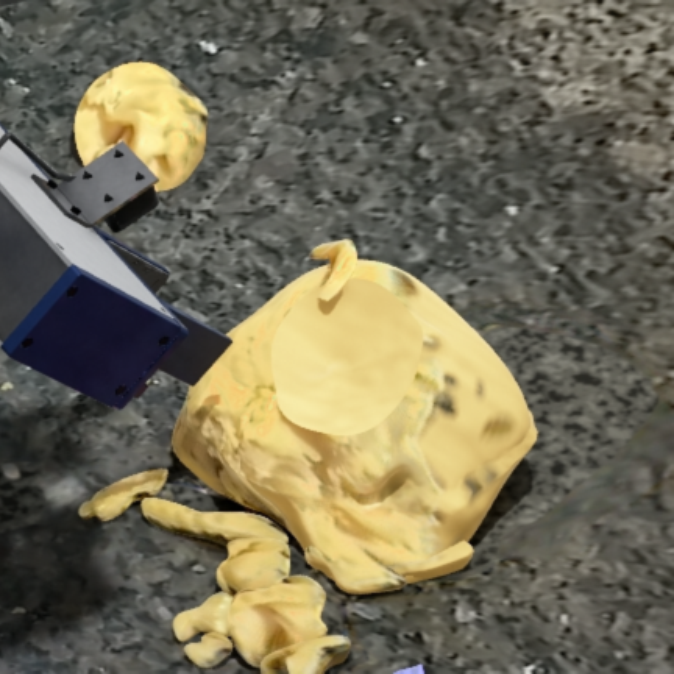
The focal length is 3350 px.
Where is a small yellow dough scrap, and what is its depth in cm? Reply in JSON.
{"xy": [155, 481], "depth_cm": 150.6}
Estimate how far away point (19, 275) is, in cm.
129.9
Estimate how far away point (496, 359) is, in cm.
149.3
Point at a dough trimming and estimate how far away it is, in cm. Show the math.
Position in the image: (180, 515)
Opposite edges: (145, 515), (288, 538)
Span in the image = sqrt((288 - 145)**2 + (538 - 515)**2) = 145 px
True span ~ 6.4 cm
Distance from the camera = focal length * true span / span in the image = 3350 * 6.4 / 145 = 147.9 cm
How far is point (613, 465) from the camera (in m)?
1.536
